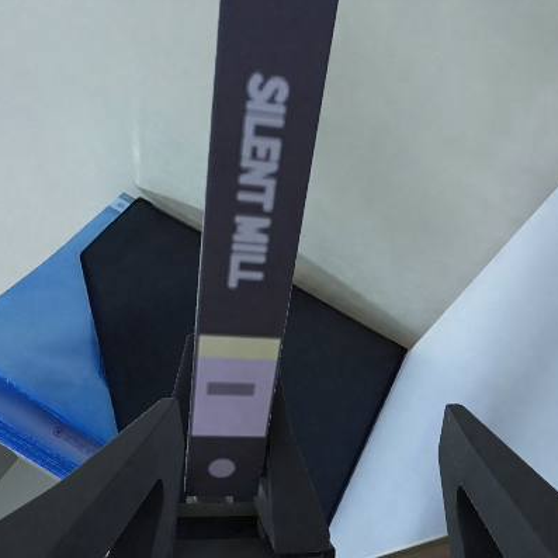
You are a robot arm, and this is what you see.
- How should I move — left/right, up/down — so the gripper aims at the black book at 241,256?
A) 21 millimeters to the right / 7 millimeters up
B) 21 millimeters to the left / 7 millimeters up
- B)
- Is the gripper going to be short of the blue folders at 52,361 even after moving 500 millimeters in the direction it points?
A) No
B) Yes
- A)
- Camera distance of the black book at 241,256?
A) 317 millimeters
B) 77 millimeters
C) 156 millimeters
- C)
- How far left/right must the TCP travel to sit in line with the blue folders at 52,361?
A) 227 millimeters to the right
B) 227 millimeters to the left
- B)
- The spot at 297,381 closer than 240 millimeters to the fingertips?
A) Yes
B) No
- B)
- The spot at 48,387 on the left side of the tool?
A) Yes
B) No
- A)
- How far are the fingers' ends from the spot at 257,294?
A) 32 millimeters
B) 60 millimeters
C) 17 millimeters
D) 9 millimeters
- B)
